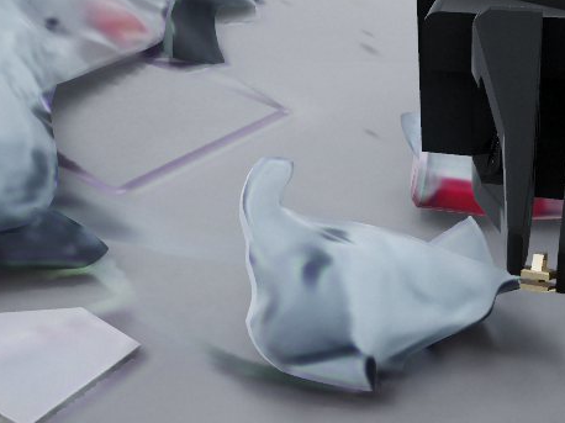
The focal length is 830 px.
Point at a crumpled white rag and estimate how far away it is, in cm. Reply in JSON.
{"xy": [342, 334], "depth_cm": 28.7}
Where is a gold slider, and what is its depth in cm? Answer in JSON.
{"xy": [538, 274], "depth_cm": 19.6}
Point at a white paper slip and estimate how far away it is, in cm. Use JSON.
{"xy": [19, 361], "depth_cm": 30.5}
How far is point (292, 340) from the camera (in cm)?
29.0
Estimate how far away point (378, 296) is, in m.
0.289
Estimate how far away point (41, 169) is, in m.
0.391
